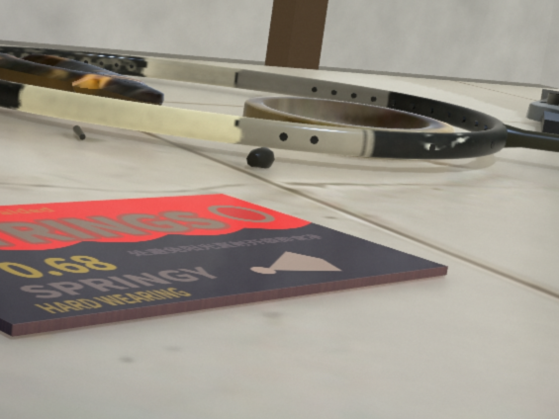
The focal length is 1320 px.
How far is the point at (337, 251) from me, looking through this camera? (Unit: millimetres) -> Around 325 mm.
What distance separates the small black cylinder at (264, 157) from the camera? (Unit: millimetres) -> Roughly 444 mm.
The point at (251, 211) and the small black cylinder at (264, 157): distance? (Unit: millimetres) -> Approximately 87 mm.
From where the camera stands, is the point at (471, 119) or the point at (251, 211) closer? -> The point at (251, 211) is the nearer one.
how far the point at (471, 119) from the point at (337, 251)
(Unit: millimetres) -> Estimated: 282 mm.
